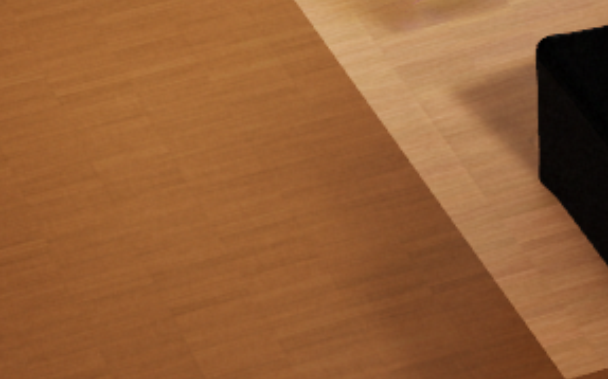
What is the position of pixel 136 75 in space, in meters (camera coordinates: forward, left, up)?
(5.130, 0.276, 0.188)

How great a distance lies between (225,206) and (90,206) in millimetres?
213

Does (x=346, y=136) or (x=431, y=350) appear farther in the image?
(x=346, y=136)

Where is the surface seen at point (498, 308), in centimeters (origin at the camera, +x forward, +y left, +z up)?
(454.6, -28.4, -17.3)

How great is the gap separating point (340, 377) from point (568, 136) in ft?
1.666

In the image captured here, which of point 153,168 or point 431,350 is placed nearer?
point 431,350

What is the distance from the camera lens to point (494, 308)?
4547 millimetres

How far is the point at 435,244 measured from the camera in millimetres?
4685

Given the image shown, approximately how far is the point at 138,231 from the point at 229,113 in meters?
0.337

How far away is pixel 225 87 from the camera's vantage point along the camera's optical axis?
16.660 ft

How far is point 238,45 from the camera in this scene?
5179 mm

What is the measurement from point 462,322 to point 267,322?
28.5 cm

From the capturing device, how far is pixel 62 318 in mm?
4607

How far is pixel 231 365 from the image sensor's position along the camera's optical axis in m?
4.486

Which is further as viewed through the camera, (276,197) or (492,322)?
(276,197)

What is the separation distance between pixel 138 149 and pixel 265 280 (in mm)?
421

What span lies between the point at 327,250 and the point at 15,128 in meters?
0.633

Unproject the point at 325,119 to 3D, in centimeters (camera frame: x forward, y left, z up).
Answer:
(498.0, -3.4, 11.2)

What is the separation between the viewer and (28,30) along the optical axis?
17.287 feet

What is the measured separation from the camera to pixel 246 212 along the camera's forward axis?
4.789 metres

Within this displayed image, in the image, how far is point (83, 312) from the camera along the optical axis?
461.6cm
